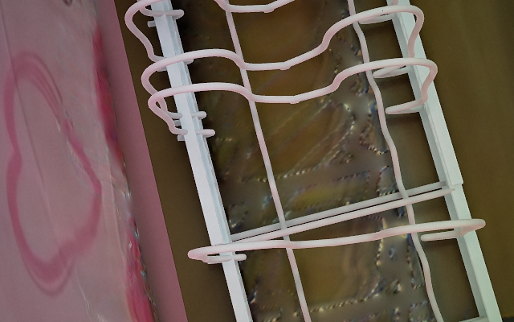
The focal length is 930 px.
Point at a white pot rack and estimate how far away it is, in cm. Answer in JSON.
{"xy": [426, 72], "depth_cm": 64.4}
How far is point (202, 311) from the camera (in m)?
0.668
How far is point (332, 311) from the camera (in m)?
0.662
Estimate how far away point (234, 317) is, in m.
0.666
